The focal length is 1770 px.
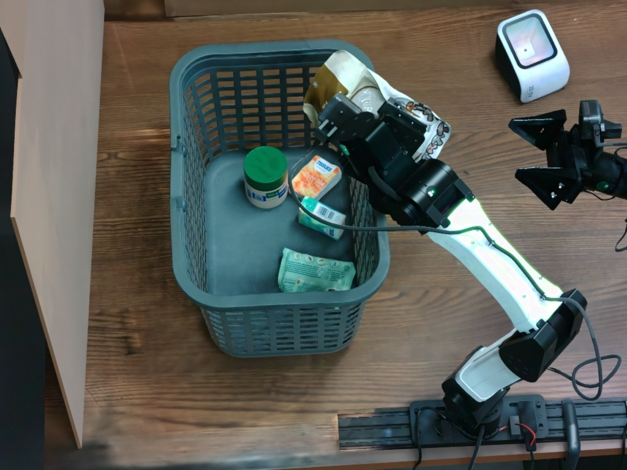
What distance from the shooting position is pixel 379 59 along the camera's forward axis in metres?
2.952

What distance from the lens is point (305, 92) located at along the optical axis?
2.700 meters

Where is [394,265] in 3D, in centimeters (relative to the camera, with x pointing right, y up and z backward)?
(12.6, -4.7, -276.2)

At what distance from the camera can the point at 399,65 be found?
115.98 inches

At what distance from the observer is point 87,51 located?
2.769 meters

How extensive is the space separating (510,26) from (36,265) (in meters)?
1.016

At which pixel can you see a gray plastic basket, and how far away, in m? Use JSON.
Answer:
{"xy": [264, 319], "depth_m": 2.516}

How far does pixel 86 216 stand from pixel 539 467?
0.990 meters

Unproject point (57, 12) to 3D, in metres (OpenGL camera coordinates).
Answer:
(-0.353, 0.308, -2.445)

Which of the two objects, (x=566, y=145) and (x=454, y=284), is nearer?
(x=566, y=145)

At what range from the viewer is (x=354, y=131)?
7.205 feet

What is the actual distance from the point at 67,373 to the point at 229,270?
1.171 ft

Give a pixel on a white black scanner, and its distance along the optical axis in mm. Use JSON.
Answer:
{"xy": [531, 32], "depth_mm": 2904}

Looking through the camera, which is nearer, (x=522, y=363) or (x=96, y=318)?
(x=522, y=363)

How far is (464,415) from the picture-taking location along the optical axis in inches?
98.34

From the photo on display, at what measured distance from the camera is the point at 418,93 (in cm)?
291.8

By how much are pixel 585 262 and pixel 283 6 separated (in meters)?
0.677

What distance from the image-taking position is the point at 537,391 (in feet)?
8.713

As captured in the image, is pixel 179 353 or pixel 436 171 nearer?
pixel 436 171
